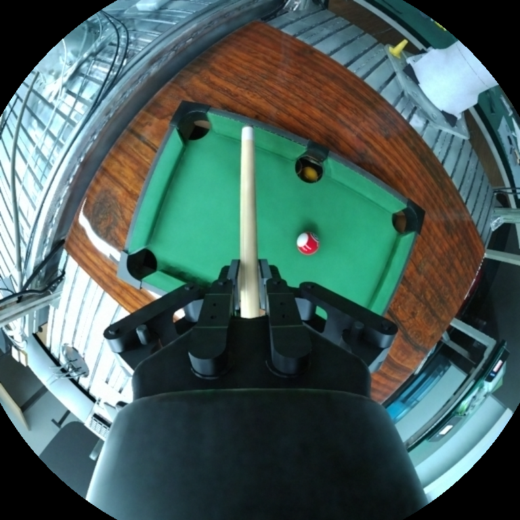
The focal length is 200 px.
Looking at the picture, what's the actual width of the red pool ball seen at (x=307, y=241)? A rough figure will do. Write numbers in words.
One inch

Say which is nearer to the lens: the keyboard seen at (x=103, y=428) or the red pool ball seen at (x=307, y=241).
The red pool ball

